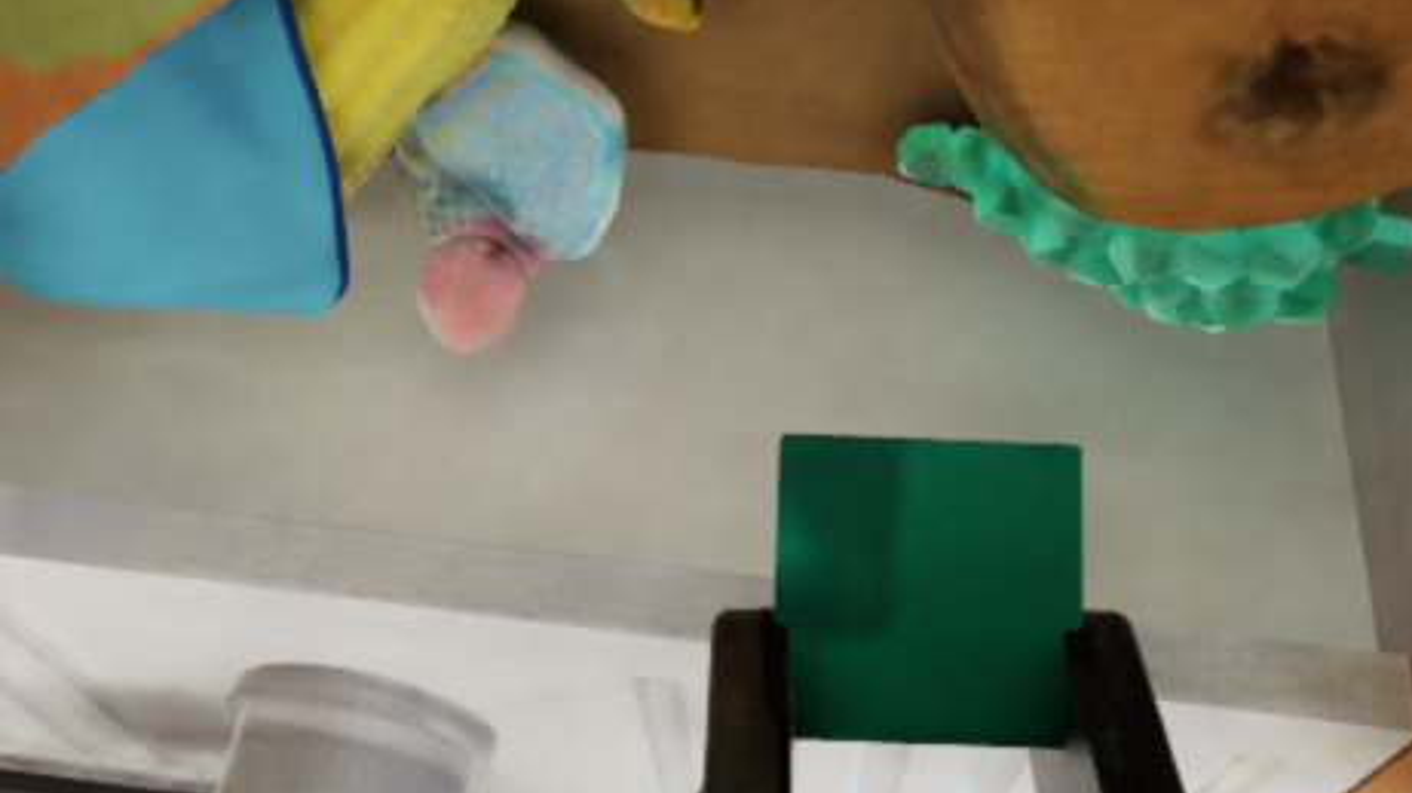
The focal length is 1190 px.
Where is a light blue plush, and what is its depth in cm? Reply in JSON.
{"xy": [513, 176], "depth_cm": 18.0}
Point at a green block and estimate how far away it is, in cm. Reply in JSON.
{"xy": [935, 567], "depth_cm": 11.2}
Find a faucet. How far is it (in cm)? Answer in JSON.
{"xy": [353, 770], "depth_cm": 18.9}
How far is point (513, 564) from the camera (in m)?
0.174
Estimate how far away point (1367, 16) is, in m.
0.115
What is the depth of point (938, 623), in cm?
11.1
